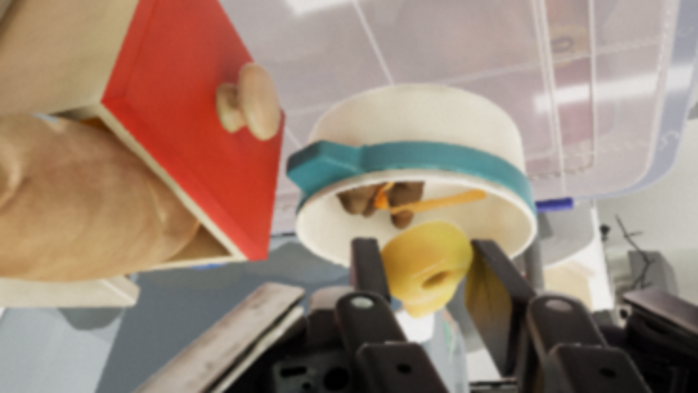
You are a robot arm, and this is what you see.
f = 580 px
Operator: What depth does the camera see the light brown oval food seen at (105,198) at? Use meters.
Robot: 0.178 meters
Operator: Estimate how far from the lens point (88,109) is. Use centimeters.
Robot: 18.2 centimeters
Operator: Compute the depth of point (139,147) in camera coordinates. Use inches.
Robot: 7.8 inches
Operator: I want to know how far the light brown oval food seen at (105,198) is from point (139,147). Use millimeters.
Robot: 27 millimeters
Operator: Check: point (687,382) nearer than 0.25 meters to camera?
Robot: yes
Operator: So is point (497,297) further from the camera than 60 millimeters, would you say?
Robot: yes
